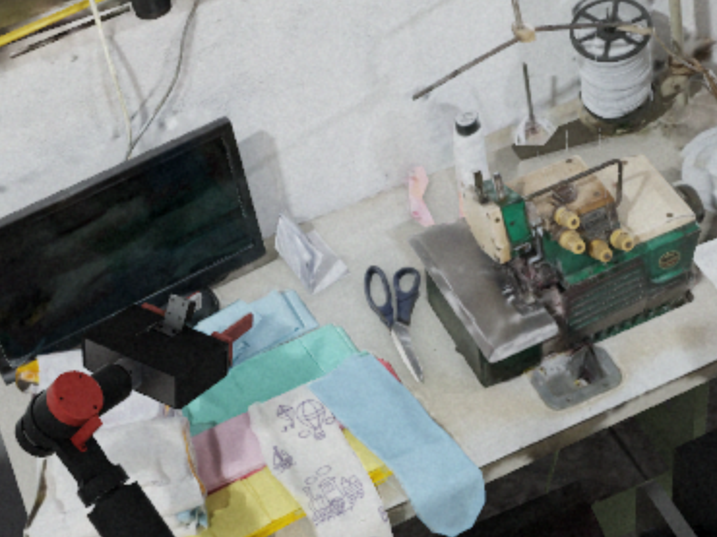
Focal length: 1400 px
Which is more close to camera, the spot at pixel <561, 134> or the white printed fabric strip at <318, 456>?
the white printed fabric strip at <318, 456>
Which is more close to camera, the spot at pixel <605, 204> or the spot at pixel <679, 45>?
the spot at pixel <605, 204>
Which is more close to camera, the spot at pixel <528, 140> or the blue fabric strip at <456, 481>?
the blue fabric strip at <456, 481>
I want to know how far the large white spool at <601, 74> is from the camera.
1.98 meters
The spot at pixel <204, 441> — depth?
1.82 meters
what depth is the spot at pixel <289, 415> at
1.83 meters
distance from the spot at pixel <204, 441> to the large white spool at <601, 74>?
0.76 meters
